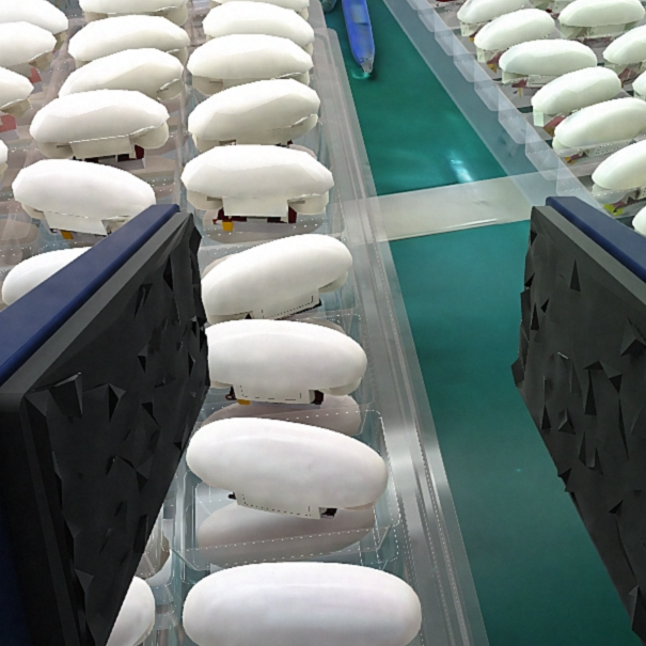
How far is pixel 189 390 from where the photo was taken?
0.084 meters

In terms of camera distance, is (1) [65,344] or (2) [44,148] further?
(2) [44,148]

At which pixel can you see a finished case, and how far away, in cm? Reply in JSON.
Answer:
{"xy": [599, 117], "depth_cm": 37.4}

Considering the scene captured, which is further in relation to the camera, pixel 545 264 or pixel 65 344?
pixel 545 264

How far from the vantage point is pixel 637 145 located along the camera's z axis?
0.350m

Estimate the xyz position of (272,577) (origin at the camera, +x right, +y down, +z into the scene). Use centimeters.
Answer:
(-1.3, 6.4, 17.2)

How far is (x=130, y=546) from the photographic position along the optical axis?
0.199 ft

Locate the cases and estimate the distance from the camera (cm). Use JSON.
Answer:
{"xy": [91, 193], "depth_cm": 26.5}

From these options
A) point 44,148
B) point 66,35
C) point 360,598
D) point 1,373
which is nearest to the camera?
point 1,373

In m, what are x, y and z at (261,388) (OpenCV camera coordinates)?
(-0.021, 0.022, 0.229)

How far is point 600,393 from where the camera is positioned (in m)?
0.062

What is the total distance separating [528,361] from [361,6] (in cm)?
53.5

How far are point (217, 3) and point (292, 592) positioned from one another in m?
0.339

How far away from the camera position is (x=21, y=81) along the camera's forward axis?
32.8 cm

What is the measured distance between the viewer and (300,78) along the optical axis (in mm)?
338

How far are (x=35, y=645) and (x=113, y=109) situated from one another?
286 mm

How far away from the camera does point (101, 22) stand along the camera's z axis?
1.129 feet

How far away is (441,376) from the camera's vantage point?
323 millimetres

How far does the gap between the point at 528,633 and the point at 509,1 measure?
42.7cm
